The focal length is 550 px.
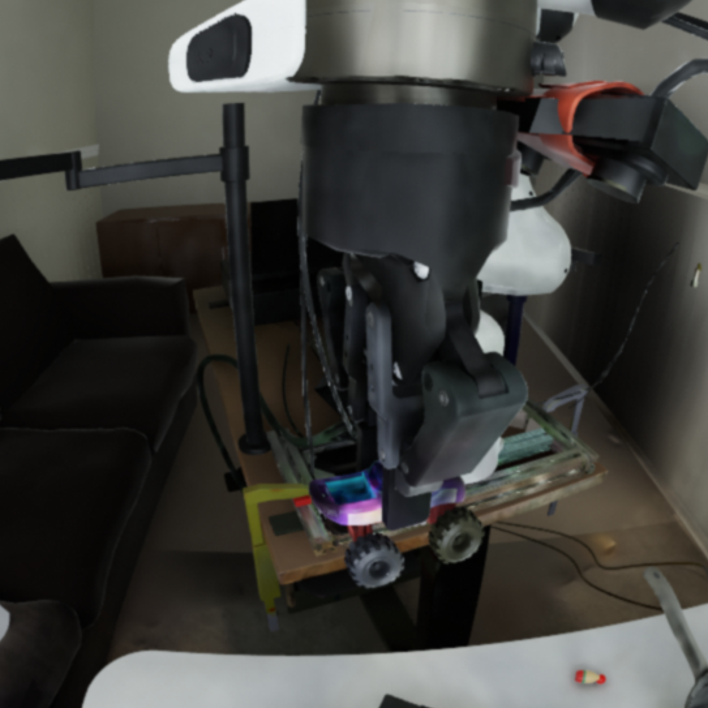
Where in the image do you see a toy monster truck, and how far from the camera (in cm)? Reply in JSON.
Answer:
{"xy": [351, 503], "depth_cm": 23.2}

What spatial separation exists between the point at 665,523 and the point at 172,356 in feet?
6.562

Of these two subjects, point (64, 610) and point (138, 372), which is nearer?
point (64, 610)

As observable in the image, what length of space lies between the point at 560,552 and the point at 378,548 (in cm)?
168.1

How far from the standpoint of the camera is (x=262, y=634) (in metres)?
1.392

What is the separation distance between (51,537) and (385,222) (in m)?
1.317

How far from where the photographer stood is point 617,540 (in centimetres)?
169.5

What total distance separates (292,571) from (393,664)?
19.7 centimetres

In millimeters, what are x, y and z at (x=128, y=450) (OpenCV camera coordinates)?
(-661, 277, 1490)

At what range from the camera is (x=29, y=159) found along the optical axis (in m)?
0.571

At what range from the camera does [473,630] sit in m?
1.399

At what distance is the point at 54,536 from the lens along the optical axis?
114.3cm

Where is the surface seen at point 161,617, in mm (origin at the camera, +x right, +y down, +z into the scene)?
(-580, 772, 1422)

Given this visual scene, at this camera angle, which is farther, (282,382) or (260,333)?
(260,333)

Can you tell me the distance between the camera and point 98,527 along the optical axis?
1.213m

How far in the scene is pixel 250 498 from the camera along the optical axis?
0.727 meters

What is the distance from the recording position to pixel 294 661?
1.846 ft

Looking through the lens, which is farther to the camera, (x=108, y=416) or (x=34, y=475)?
(x=108, y=416)
